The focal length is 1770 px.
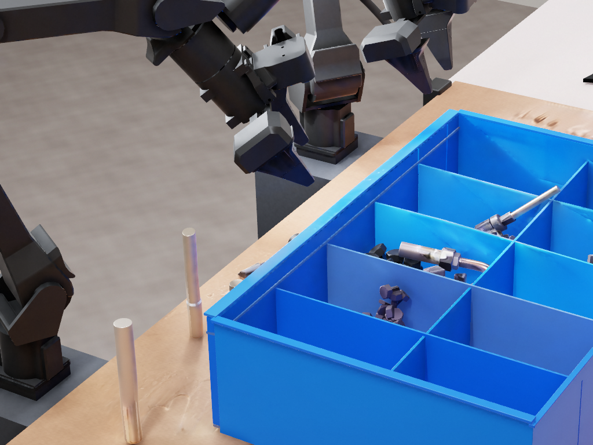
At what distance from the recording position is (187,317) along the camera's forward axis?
200.8 centimetres

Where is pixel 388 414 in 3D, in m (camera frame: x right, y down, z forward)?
(0.087, 0.182, 1.672)

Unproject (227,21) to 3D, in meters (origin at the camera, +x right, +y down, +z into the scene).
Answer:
(-0.070, -0.205, 1.806)

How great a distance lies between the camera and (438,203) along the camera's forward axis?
6.793ft

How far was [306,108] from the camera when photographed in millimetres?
2300

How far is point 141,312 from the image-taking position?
341.1 centimetres

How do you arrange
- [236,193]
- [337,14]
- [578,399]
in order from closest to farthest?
[578,399] < [337,14] < [236,193]

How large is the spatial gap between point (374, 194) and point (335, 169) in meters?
0.341

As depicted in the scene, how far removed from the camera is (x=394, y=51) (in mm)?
1973

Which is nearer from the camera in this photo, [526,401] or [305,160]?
[526,401]

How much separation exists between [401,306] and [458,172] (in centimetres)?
32.7

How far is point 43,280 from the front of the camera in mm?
1823

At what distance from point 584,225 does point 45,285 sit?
603 mm

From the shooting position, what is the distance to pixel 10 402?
1.875 metres

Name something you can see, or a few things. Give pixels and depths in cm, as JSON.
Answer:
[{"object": "upright rod", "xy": [131, 420], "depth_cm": 178.4}, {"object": "dark fittings", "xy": [388, 313], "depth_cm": 186.0}]

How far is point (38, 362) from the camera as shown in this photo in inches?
73.46

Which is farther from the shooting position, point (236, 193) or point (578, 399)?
point (236, 193)

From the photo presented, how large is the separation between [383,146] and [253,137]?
0.606 m
